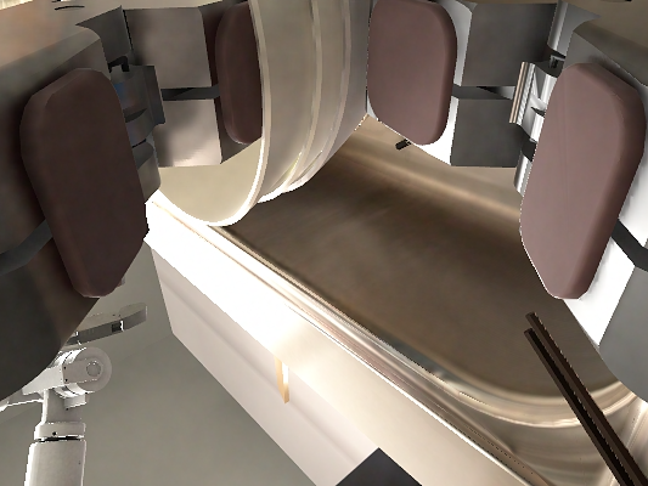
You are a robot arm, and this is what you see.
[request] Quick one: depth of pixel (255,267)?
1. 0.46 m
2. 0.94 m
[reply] 1. 0.46 m
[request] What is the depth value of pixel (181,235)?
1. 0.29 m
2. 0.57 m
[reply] 2. 0.57 m
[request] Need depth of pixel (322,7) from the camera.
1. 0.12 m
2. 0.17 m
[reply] 1. 0.12 m
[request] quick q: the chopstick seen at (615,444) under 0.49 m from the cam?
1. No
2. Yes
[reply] 2. Yes
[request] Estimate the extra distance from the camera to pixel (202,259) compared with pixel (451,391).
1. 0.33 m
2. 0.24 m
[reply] 2. 0.24 m
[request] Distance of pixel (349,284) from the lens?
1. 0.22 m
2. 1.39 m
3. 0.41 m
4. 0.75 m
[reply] 3. 0.41 m
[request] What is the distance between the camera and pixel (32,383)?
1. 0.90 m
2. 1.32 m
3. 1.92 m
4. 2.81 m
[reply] 1. 0.90 m
